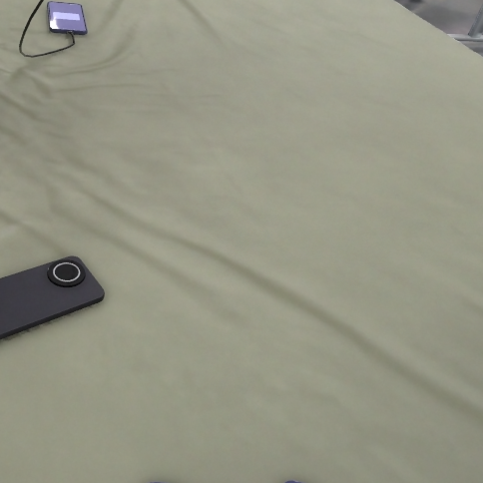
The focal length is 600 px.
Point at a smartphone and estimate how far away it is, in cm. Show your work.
Location: (63, 20)
Endpoints: (48, 16), (84, 19)
Span in pixels = sqrt((84 - 48)**2 + (19 - 16)**2) = 36 px
True span ~ 8.1 cm
Distance from the camera = focal length * true span / span in pixels = 600 * 8.1 / 36 = 135.0 cm
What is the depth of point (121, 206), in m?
0.855
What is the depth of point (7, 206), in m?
0.817
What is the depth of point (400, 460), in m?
0.597
